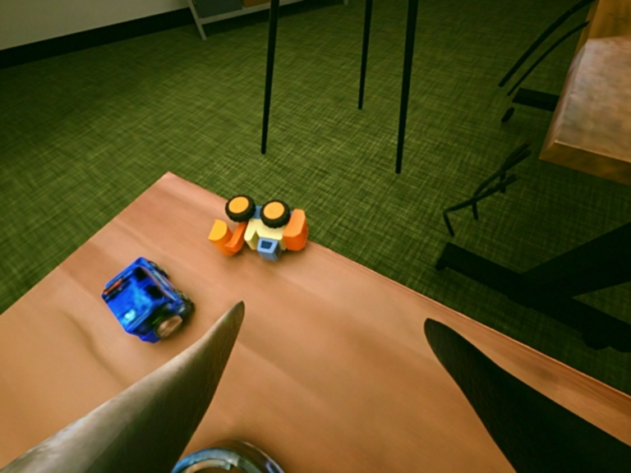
Input: How far from the camera would you say the surface at x=98, y=422 is in millimeters?
Output: 46
Input: Measure how far the blue toy car at x=128, y=291 and the surface at x=98, y=422 are from each other. Use millimeters.
Output: 219
Input: Quick one: depth of the blue toy car at x=128, y=291 in millimeters?
Output: 219
Input: What distance separates the toy tractor at x=284, y=230 from the camera in millimeters?
Output: 250
